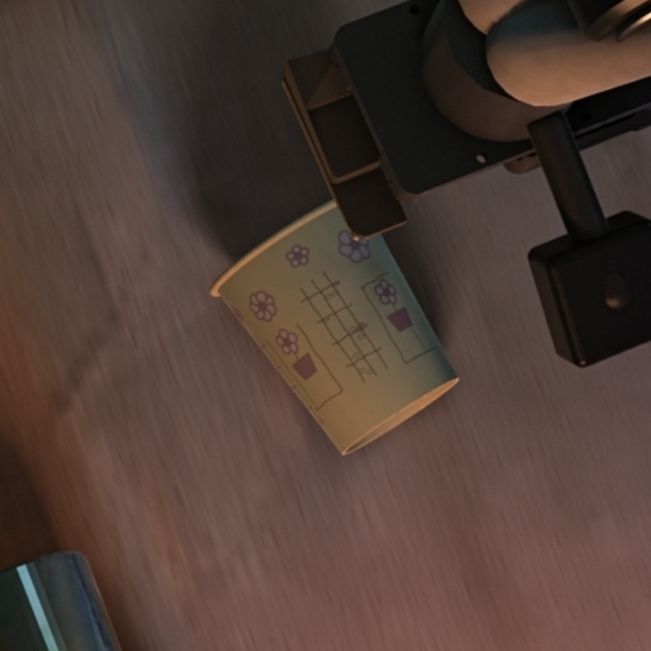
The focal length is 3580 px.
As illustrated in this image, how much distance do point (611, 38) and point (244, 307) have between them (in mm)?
290

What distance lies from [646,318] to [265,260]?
212 mm

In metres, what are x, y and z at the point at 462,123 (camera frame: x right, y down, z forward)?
(0.047, -0.069, 1.225)

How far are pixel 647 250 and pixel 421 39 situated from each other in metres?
0.108

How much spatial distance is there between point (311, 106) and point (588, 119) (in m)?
0.097

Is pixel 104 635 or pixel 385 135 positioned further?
pixel 104 635

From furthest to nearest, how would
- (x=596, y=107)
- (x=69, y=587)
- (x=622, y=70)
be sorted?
(x=69, y=587), (x=596, y=107), (x=622, y=70)

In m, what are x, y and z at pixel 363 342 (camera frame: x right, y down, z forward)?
(0.015, 0.007, 1.379)

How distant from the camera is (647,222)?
1.212 m

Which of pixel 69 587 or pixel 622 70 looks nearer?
pixel 622 70

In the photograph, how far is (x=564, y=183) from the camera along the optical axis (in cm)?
120.9

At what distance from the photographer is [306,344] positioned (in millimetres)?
1384

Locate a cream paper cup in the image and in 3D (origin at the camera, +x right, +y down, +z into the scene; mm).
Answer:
(378,362), at (21, 14, 1379)

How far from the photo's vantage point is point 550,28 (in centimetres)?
116.1

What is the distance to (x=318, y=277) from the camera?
1380mm

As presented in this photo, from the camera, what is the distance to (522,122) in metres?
1.211

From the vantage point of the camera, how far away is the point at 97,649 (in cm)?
135.1

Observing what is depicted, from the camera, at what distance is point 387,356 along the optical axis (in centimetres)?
138.0
